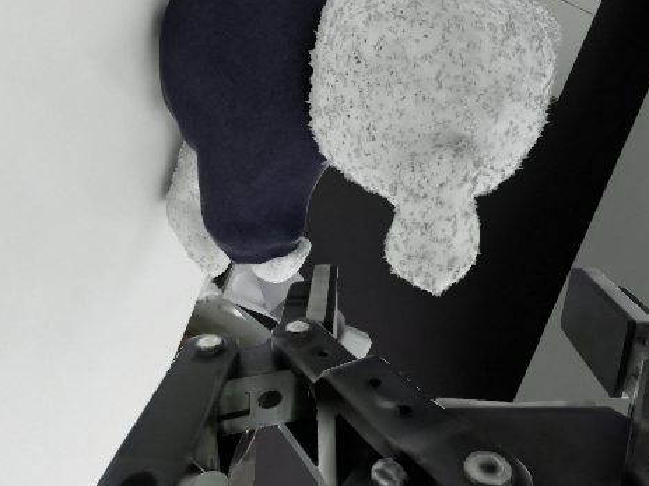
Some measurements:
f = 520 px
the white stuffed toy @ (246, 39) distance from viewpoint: 242mm
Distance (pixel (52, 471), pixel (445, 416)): 427mm
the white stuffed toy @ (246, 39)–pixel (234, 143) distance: 46mm
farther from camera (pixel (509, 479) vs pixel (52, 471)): Pixel (52, 471)
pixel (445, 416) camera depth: 79mm
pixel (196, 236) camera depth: 366mm
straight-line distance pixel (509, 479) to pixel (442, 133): 147mm
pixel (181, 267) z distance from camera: 518mm
